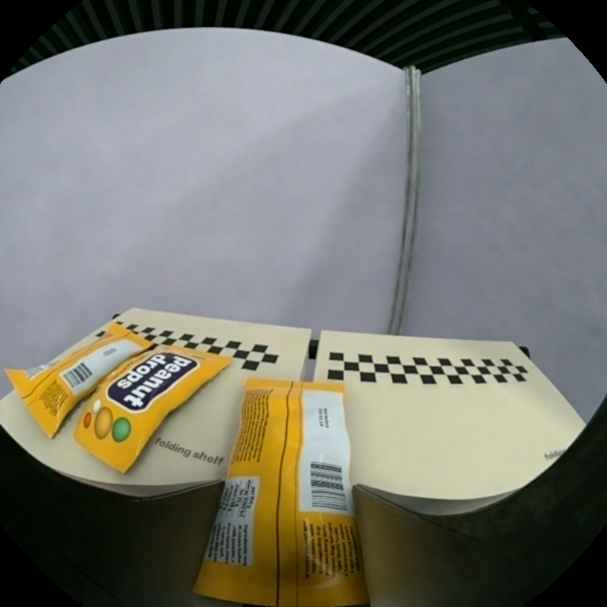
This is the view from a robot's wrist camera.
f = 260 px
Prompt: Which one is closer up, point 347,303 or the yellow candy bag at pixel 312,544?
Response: The yellow candy bag at pixel 312,544

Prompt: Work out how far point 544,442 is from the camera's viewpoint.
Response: 100 mm

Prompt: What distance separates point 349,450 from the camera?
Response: 104 mm

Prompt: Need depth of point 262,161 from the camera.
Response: 403 mm

